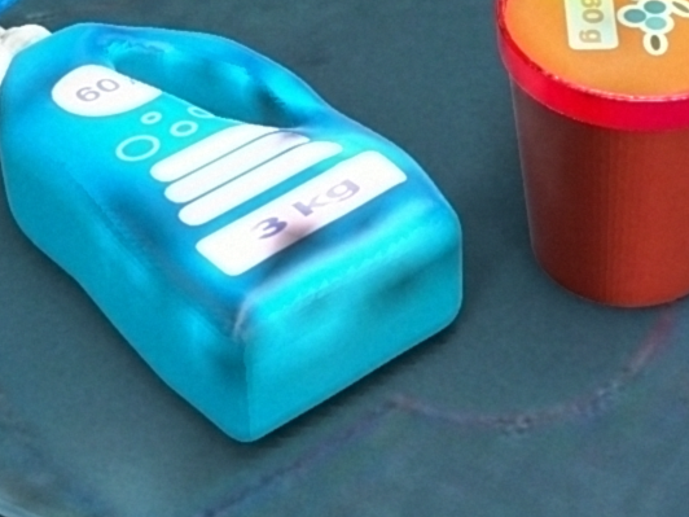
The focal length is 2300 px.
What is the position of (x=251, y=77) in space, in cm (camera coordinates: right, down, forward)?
(-4.0, -7.8, 100.1)

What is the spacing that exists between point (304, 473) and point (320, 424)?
2.7 centimetres

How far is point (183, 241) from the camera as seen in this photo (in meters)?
0.894

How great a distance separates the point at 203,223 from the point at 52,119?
0.093 metres

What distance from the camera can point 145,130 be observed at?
943 mm

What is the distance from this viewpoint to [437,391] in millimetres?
936

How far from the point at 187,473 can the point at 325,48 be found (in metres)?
0.271

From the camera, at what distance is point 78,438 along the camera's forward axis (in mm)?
925

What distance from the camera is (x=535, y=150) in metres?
0.926

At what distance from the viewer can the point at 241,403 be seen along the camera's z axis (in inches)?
34.92

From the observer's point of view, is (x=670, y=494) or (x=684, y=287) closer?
(x=670, y=494)

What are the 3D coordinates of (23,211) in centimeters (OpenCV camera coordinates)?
(-13.5, -2.0, 97.7)

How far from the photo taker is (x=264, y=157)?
92.8cm

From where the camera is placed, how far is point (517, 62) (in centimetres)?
89.3

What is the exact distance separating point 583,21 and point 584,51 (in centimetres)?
1.9
